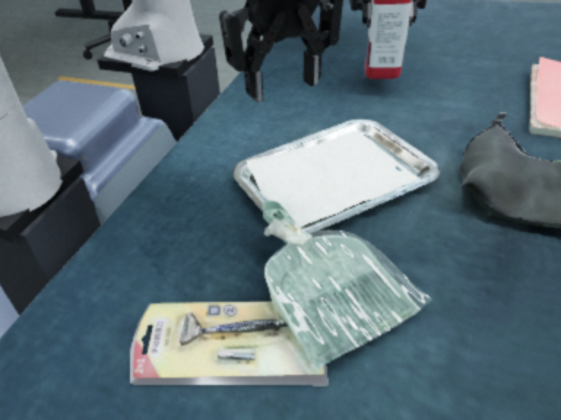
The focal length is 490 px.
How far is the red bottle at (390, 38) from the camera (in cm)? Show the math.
True size: about 6.1 cm
Opposite edges: (368, 36), (406, 41)
Size in the image = sqrt((406 - 368)^2 + (41 - 36)^2) = 38 px
Depth = focal length * true size / size in the image = 490 * 6.1 / 38 = 78.7 cm
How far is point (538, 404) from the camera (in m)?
0.450
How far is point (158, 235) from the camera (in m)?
0.672
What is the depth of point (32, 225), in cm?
72.0
